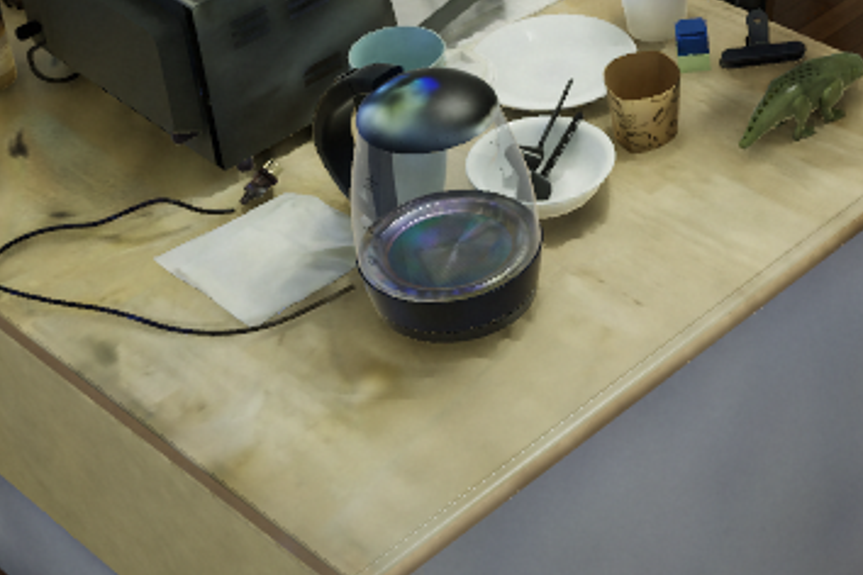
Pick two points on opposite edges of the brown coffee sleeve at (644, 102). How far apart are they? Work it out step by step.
Real size ≈ 6.9 cm
Edge pixels: (607, 102), (680, 102)
Size in pixels = 680 − 607 = 73 px
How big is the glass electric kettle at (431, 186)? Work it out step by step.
Real size ≈ 23.7 cm
Edge pixels: (388, 63), (480, 326)
Size in pixels = √((480 − 388)² + (326 − 63)²) = 279 px
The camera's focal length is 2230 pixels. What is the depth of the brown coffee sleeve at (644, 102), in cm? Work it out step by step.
Distance = focal length × real size ÷ size in pixels = 2230 × 6.9 ÷ 73 = 210.8 cm
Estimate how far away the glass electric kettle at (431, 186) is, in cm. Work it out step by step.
Distance = focal length × real size ÷ size in pixels = 2230 × 23.7 ÷ 279 = 189.4 cm
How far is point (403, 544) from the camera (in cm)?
173.4
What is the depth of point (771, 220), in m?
2.025
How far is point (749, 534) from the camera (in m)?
2.109
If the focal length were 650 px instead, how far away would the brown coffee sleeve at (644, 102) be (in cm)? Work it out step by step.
Distance = focal length × real size ÷ size in pixels = 650 × 6.9 ÷ 73 = 61.4 cm
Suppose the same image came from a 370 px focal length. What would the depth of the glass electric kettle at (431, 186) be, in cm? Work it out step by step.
Distance = focal length × real size ÷ size in pixels = 370 × 23.7 ÷ 279 = 31.4 cm
